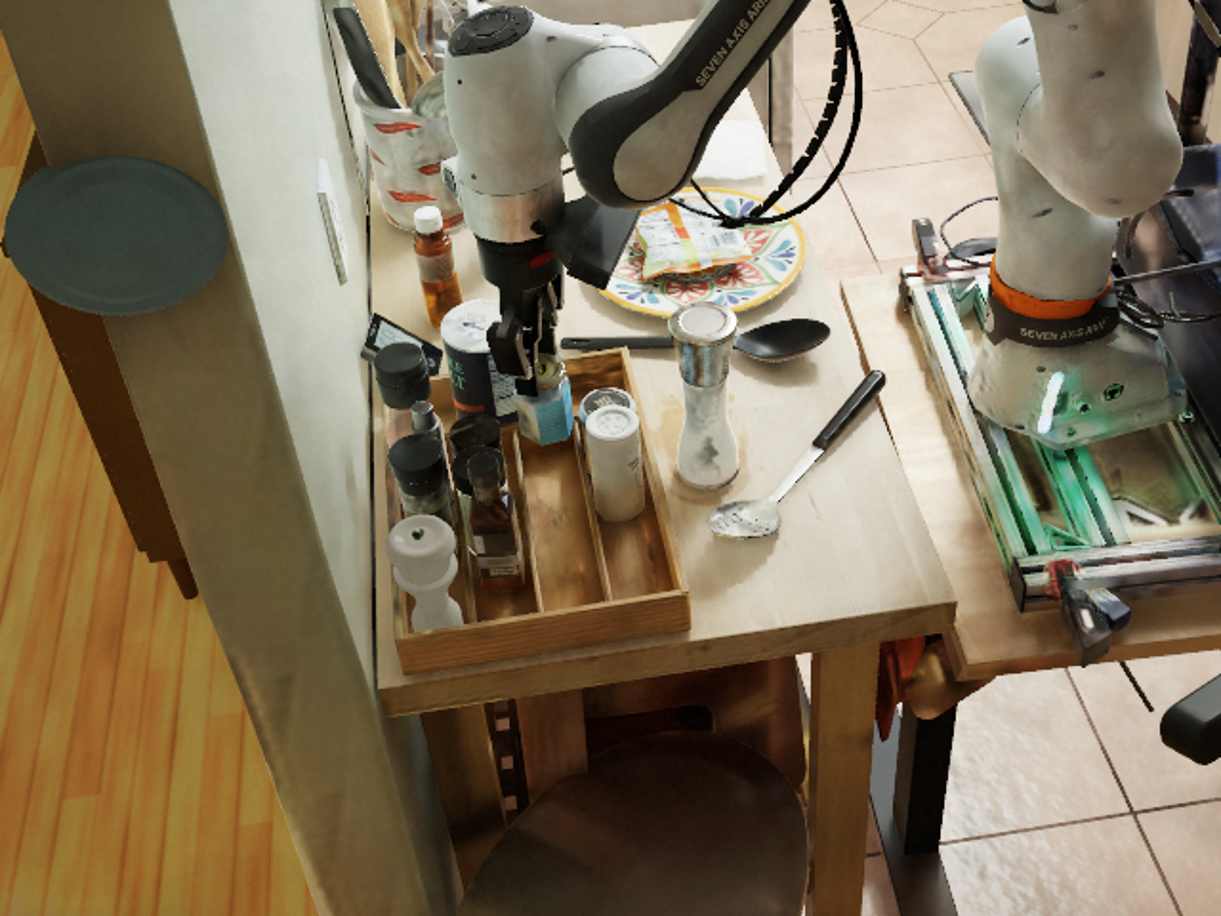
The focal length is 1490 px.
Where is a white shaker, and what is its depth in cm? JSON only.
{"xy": [622, 493], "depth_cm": 143.2}
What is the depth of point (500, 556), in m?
1.370
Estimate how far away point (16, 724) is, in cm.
252.3
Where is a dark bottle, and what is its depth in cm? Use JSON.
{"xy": [491, 542], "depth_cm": 135.8}
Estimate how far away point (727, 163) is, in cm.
191.8
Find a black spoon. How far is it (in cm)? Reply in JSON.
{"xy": [771, 340], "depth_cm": 165.6}
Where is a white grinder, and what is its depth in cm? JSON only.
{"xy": [426, 558], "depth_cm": 126.9}
